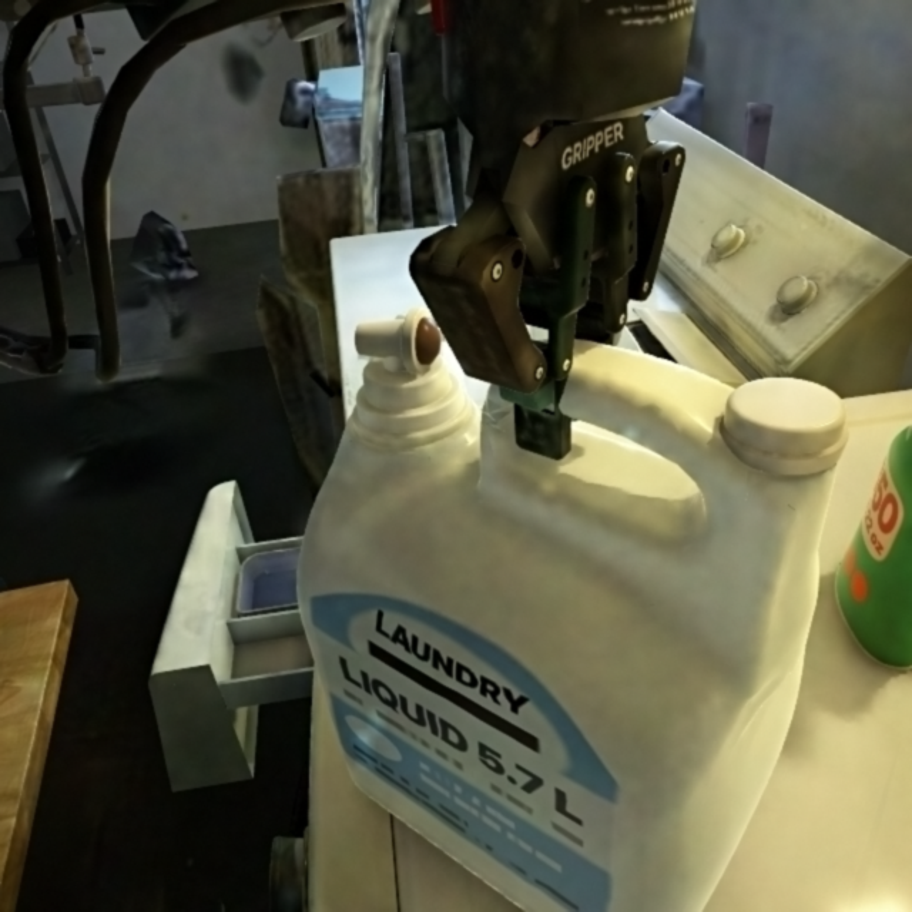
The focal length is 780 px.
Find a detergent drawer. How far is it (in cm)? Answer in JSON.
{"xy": [228, 622], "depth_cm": 65.5}
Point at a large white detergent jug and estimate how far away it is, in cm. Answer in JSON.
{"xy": [586, 741], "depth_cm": 28.0}
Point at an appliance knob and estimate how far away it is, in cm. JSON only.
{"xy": [793, 299], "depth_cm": 91.0}
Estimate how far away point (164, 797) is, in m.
1.59
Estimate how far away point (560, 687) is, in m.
0.28
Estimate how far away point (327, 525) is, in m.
0.36
